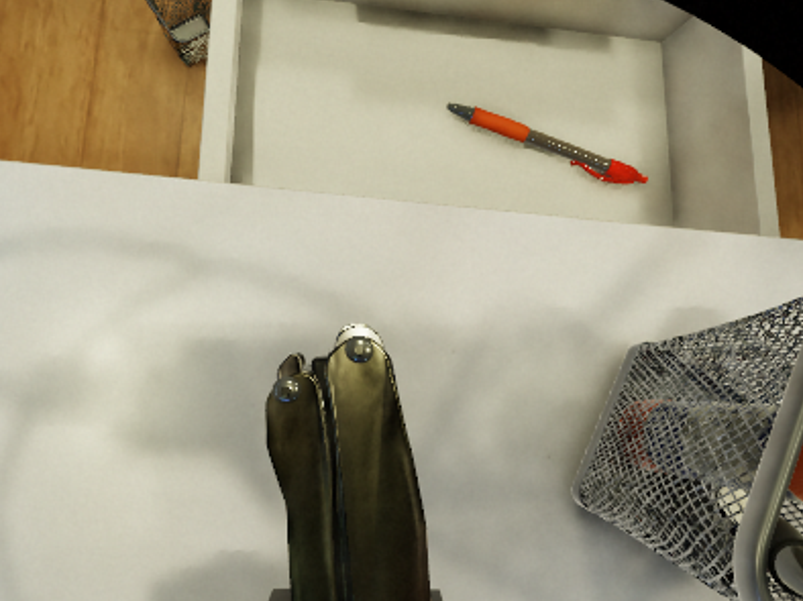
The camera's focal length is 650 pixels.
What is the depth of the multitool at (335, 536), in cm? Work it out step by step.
Physical span ~ 3.3 cm
Edges: (287, 541), (425, 527)
Span in the image = sqrt((425 - 287)**2 + (541 - 527)**2) = 139 px
Distance from the camera = focal length * physical span / span in the image = 650 * 3.3 / 139 = 15.4 cm
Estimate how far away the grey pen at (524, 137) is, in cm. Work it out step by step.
Physical span ~ 14.2 cm
Edges: (446, 107), (642, 183)
Span in the image = sqrt((642 - 446)**2 + (183 - 107)**2) = 210 px
Distance from the camera = focal length * physical span / span in the image = 650 * 14.2 / 210 = 44.0 cm
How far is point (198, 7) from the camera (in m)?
1.043
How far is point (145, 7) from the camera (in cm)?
102.7
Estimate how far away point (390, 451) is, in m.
0.152
